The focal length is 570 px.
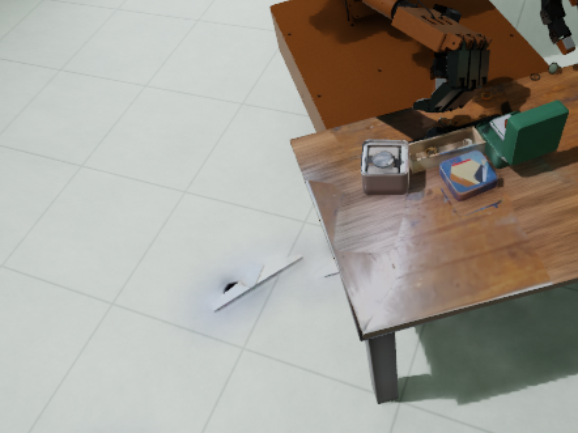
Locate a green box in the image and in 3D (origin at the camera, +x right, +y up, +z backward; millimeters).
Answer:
(522, 131), at (406, 148, -973)

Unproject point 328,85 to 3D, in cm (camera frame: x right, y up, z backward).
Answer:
(10.5, 34.0, -148.0)

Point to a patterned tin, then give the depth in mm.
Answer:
(462, 181), 1072 mm

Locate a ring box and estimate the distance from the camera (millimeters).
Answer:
[455, 139], 1148 millimeters

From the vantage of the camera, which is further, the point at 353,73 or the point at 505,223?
the point at 353,73

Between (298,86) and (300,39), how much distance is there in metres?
0.13

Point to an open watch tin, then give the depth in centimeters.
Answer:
[402, 183], 107.5 centimeters

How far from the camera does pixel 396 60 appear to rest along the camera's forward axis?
1494 mm

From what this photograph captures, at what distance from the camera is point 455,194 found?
3.496 ft

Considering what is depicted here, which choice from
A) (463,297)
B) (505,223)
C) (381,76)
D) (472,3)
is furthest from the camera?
(472,3)

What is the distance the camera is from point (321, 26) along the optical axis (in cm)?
163.6

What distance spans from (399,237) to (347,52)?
69.5 cm

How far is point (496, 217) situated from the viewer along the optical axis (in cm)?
103.7

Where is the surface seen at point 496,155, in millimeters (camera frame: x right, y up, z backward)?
(399, 118, -1079)

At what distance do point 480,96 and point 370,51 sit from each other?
40.6 cm

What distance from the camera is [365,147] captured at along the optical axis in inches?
43.93

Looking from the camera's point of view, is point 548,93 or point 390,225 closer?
point 390,225

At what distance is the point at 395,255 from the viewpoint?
102.7 centimetres

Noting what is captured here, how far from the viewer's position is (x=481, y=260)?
3.248 feet

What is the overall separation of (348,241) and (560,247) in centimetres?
37.3

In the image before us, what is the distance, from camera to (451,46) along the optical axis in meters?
1.01
